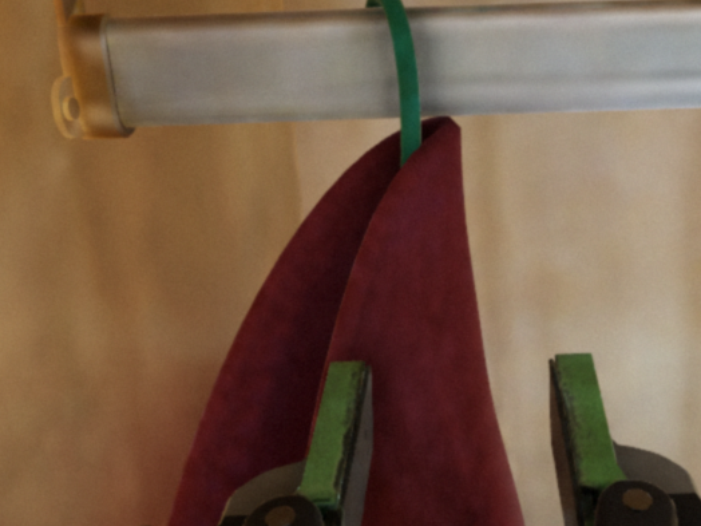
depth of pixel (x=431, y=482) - 7 inches
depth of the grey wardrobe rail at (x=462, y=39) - 8 inches
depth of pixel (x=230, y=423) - 9 inches
